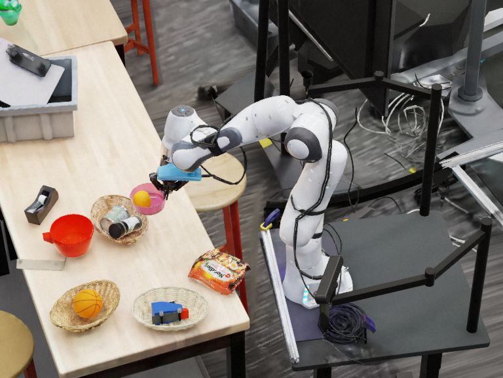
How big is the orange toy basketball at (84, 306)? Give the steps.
Physical size ≈ 8.8 cm
Opposite edges: (77, 314), (98, 293)
Size in the image = √((98 − 77)² + (314 − 293)²) = 30 px
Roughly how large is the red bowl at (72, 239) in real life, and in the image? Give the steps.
Physical size ≈ 14.3 cm
Opposite edges: (55, 220), (89, 248)
Size in the image = √((89 − 55)² + (248 − 220)²) = 44 px
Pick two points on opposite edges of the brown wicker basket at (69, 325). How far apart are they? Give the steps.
Physical size ≈ 22.5 cm
Opposite edges: (49, 319), (120, 295)
Size in the image = √((120 − 49)² + (319 − 295)²) = 75 px
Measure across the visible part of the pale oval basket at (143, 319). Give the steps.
Physical size ≈ 23.7 cm
Opposite edges: (130, 308), (209, 308)
Size in the image = 209 − 130 = 79 px
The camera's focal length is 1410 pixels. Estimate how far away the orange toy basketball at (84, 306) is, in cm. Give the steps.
Distance from the camera = focal length × physical size ÷ size in the image = 1410 × 8.8 ÷ 30 = 413.6 cm
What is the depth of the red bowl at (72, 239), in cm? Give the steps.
Distance from the camera = focal length × physical size ÷ size in the image = 1410 × 14.3 ÷ 44 = 458.2 cm
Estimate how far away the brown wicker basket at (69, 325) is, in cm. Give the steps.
Distance from the camera = focal length × physical size ÷ size in the image = 1410 × 22.5 ÷ 75 = 423.0 cm
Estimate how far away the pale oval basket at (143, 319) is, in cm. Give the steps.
Distance from the camera = focal length × physical size ÷ size in the image = 1410 × 23.7 ÷ 79 = 423.0 cm
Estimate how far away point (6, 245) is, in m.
5.883
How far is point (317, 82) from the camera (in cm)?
572.7
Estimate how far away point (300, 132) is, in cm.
398.3
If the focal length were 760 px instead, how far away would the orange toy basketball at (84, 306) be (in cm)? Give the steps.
Distance from the camera = focal length × physical size ÷ size in the image = 760 × 8.8 ÷ 30 = 222.9 cm
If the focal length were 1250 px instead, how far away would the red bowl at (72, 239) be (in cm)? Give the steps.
Distance from the camera = focal length × physical size ÷ size in the image = 1250 × 14.3 ÷ 44 = 406.2 cm
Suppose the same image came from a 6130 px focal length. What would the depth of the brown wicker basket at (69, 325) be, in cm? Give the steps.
Distance from the camera = focal length × physical size ÷ size in the image = 6130 × 22.5 ÷ 75 = 1839.0 cm
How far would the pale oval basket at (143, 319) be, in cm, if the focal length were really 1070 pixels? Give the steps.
Distance from the camera = focal length × physical size ÷ size in the image = 1070 × 23.7 ÷ 79 = 321.0 cm
